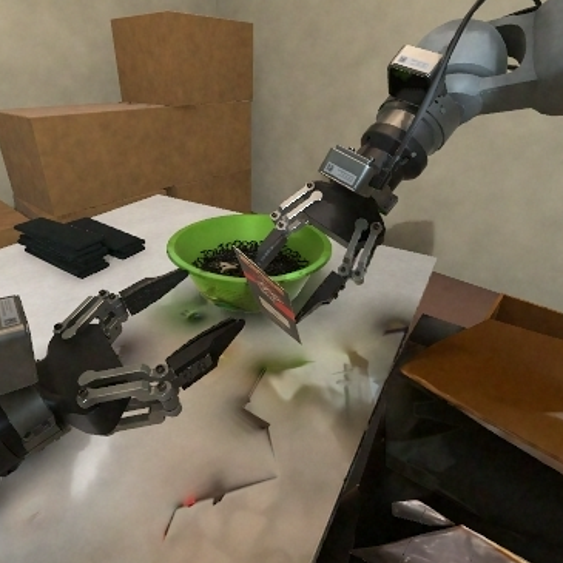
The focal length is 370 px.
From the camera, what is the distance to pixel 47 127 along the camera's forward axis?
1296mm

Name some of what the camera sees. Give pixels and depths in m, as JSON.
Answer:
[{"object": "green plastic basin", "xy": [184, 244], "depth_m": 0.796}, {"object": "black plastic bag", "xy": [539, 503], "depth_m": 0.422}, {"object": "brown cardboard box", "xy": [480, 370], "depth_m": 0.454}]

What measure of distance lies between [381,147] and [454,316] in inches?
58.98

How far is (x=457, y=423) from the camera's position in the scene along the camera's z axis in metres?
0.47

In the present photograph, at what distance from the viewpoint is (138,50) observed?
1.67 meters

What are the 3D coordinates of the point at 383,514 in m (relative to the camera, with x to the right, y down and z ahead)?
(0.116, 0.271, 0.477)

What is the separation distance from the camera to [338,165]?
29.9 cm

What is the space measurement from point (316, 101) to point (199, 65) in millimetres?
690

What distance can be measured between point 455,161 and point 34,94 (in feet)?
6.73

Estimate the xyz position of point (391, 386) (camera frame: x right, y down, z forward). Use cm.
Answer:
(13.9, 13.2, 51.1)

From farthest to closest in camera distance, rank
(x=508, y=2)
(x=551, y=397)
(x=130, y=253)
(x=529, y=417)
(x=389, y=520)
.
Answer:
(x=508, y=2)
(x=130, y=253)
(x=389, y=520)
(x=551, y=397)
(x=529, y=417)

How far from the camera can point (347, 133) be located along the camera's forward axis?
200.0 centimetres

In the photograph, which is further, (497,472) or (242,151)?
(242,151)

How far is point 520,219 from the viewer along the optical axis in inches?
66.14

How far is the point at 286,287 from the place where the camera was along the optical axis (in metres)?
0.70

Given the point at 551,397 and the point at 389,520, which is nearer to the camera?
the point at 551,397

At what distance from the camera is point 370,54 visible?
1.76 m

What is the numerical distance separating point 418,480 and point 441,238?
1.65 metres
